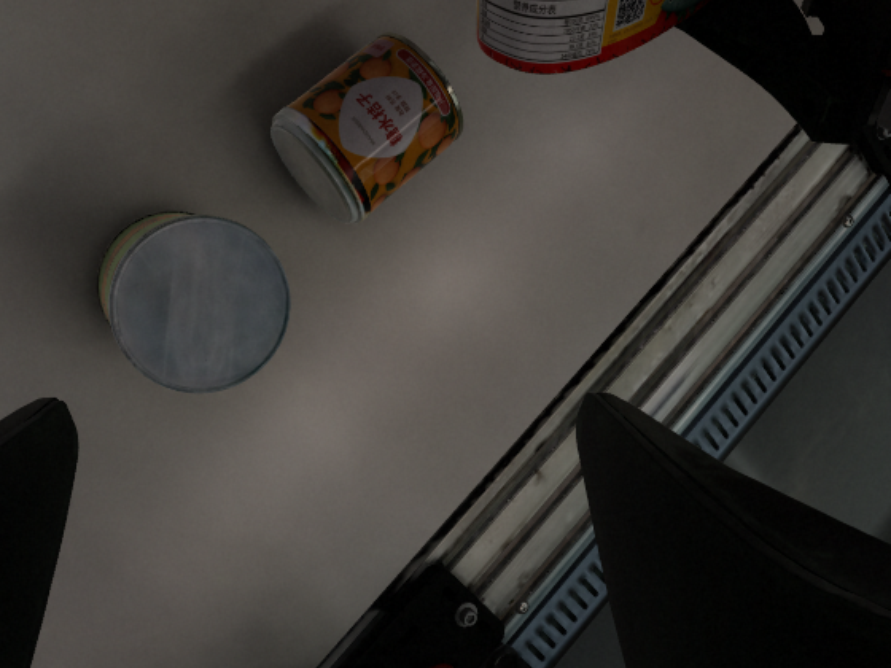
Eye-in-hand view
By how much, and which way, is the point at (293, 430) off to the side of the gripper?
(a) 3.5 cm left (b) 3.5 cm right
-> (a)
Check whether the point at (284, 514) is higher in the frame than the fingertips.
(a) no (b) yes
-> (a)
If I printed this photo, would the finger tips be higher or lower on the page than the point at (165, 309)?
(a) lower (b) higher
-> (a)
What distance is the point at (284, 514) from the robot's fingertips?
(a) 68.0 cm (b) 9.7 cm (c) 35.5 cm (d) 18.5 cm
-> (c)
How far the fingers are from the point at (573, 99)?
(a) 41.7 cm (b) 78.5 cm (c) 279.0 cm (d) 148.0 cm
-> (a)
